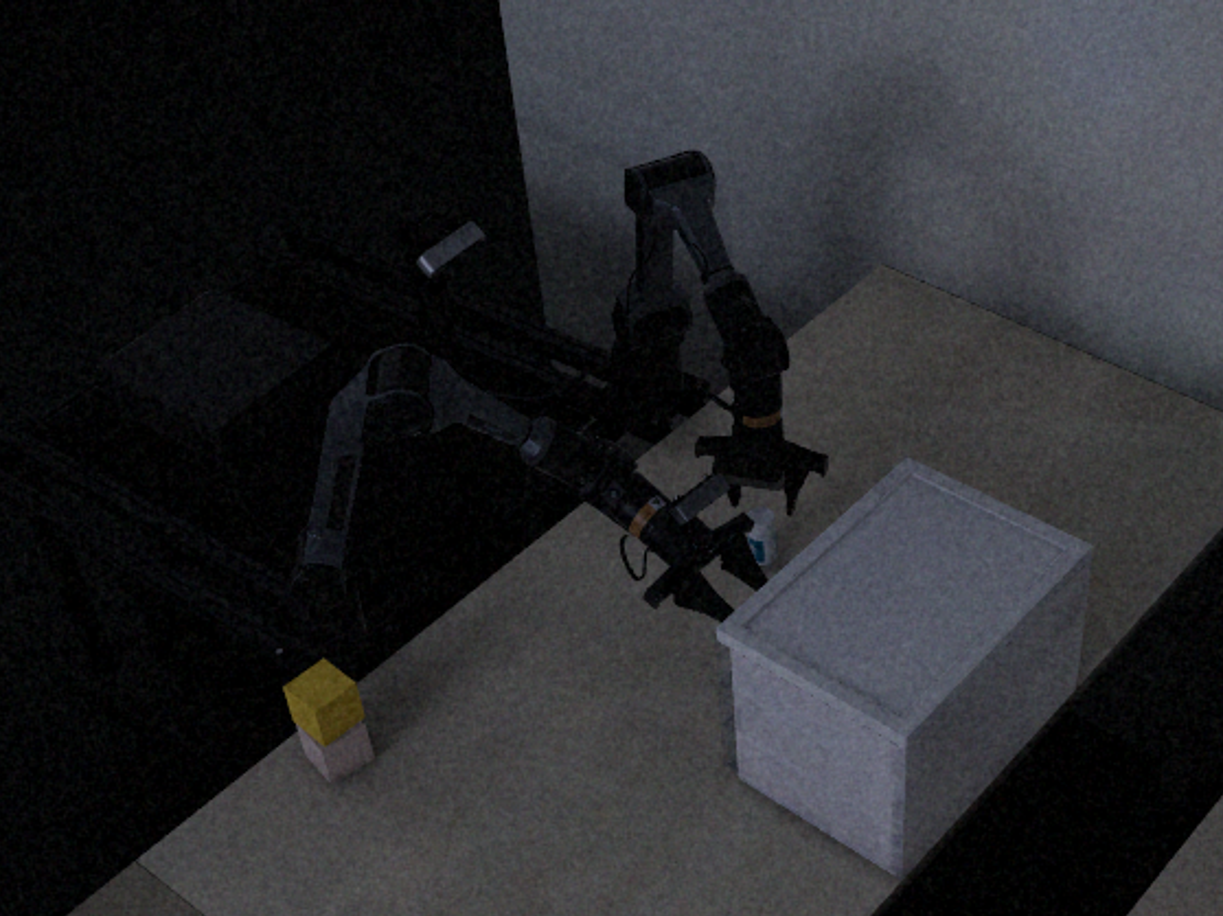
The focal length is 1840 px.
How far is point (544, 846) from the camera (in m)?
2.049
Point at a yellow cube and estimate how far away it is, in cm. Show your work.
Position in the image: (329, 715)
Edge pixels: (302, 672), (345, 730)
Span in the image = √((345 - 302)² + (730 - 672)²) = 72 px
Physical span ≈ 8.3 cm
Depth = focal length · physical span / span in the image = 1840 · 8.3 / 72 = 212.1 cm
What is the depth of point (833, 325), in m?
2.710
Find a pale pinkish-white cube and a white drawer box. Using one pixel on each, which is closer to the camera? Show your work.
Pale pinkish-white cube: pixel (356, 752), depth ≈ 213.3 cm
White drawer box: pixel (855, 724), depth ≈ 187.0 cm
Comparison: 187.0 < 213.3
Closer to the camera: white drawer box
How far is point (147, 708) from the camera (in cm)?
292.2
